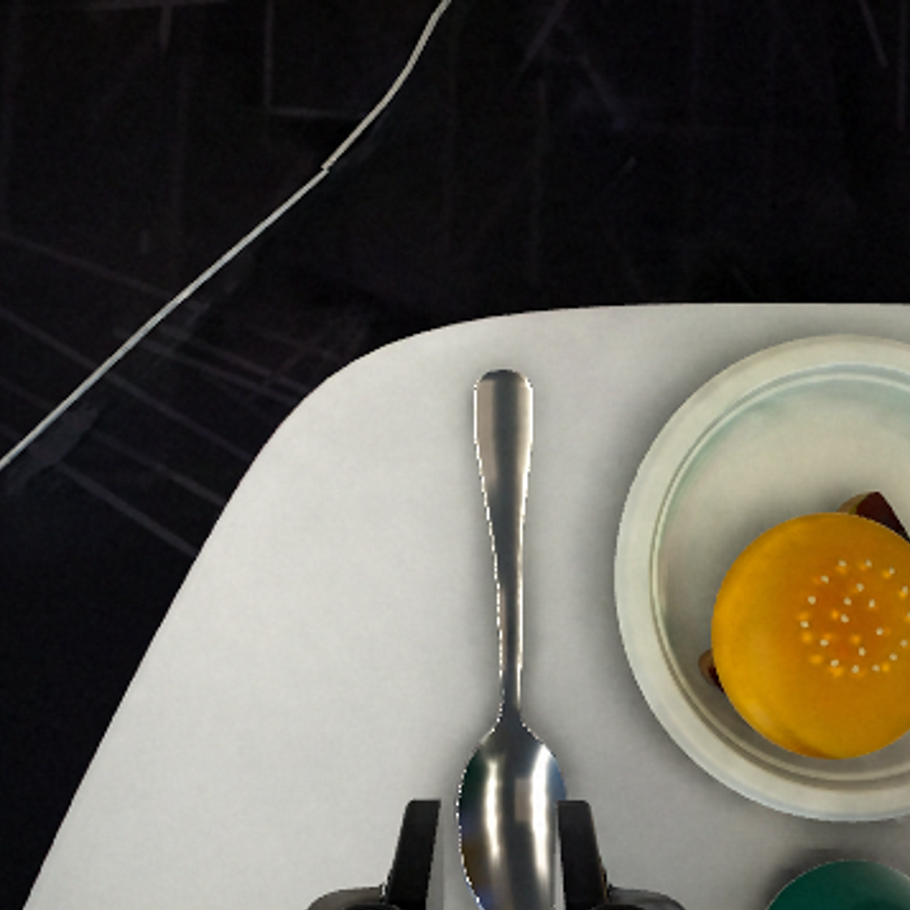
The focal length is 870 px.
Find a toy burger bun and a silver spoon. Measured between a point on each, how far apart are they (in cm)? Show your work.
Toy burger bun: at (865, 651), depth ≈ 25.4 cm
Silver spoon: at (498, 768), depth ≈ 27.1 cm
Offset in the image plane ≈ 11.4 cm
Depth offset = 27.1 - 25.4 = 1.7 cm
Total distance = √(offset in the image plane² + depth offset²) = √(11.4² + 1.7²) = 11.5 cm
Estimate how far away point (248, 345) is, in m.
1.01
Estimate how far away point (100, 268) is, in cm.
99.7
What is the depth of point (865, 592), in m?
0.26
